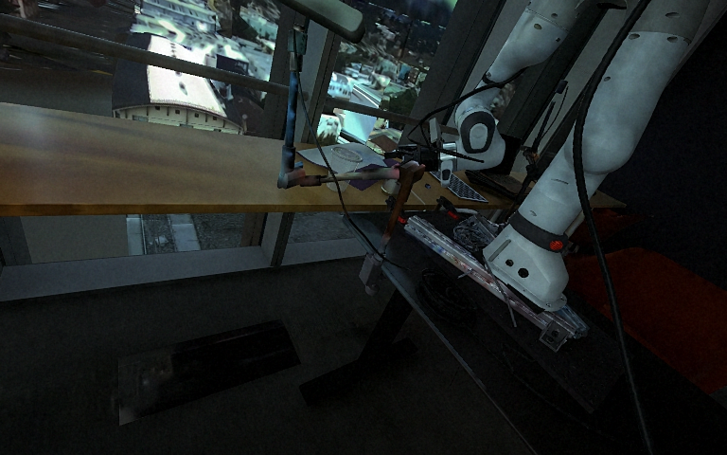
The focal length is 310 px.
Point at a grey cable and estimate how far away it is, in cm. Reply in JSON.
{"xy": [481, 245], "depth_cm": 89.3}
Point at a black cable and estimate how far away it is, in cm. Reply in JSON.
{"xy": [453, 313], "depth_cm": 59.6}
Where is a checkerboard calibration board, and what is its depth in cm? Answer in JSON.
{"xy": [456, 191], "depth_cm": 135.8}
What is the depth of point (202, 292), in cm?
136.7
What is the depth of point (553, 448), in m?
0.466
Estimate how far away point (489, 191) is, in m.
1.589
